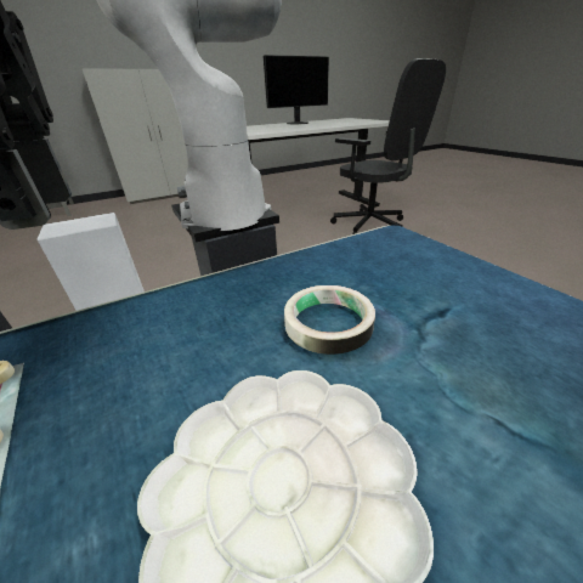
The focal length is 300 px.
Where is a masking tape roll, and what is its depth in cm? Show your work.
Location: (341, 339)
Opposite edges: (285, 320), (375, 320)
Apparent span = 375 - 285 = 90 px
Physical span: about 9.2 cm
Distance = focal length * physical span / apparent span = 300 * 9.2 / 90 = 30.7 cm
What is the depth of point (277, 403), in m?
0.246
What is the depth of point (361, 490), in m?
0.188
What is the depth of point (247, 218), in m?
0.561
